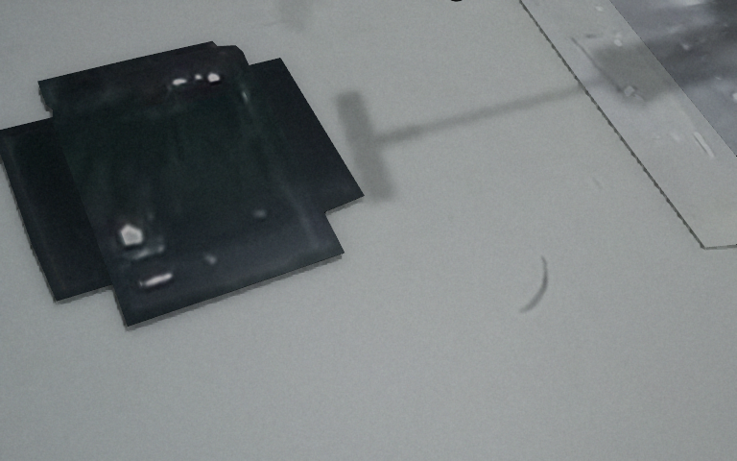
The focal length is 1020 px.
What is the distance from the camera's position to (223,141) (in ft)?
1.636

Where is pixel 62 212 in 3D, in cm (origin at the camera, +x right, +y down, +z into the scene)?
(-13.9, -0.8, 46.2)

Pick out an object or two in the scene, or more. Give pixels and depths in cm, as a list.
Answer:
- dark cross-shaped sheet (198, 149): 49.4 cm

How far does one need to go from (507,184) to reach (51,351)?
23.1cm

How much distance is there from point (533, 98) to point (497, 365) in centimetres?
16.9

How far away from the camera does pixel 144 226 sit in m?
0.463

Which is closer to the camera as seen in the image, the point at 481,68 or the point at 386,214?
the point at 386,214

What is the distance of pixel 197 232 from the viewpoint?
1.524 ft

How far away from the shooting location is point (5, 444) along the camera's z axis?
1.302ft

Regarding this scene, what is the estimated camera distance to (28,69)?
51.4 cm

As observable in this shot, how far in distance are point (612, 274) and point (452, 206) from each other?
8.3cm

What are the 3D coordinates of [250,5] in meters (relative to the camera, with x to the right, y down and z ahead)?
(-0.065, -0.125, 0.564)

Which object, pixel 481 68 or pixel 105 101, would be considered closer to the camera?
pixel 105 101

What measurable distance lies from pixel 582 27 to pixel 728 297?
0.186m

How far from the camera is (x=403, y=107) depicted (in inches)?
20.97

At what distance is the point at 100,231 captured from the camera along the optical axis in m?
0.458

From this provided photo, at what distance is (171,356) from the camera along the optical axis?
42.9 cm

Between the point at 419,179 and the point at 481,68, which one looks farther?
the point at 481,68
